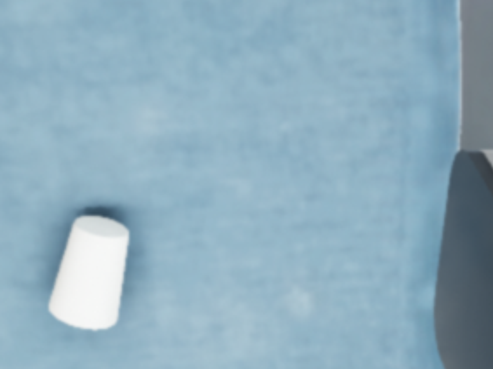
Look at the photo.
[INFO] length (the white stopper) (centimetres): 3
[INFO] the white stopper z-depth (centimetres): 42
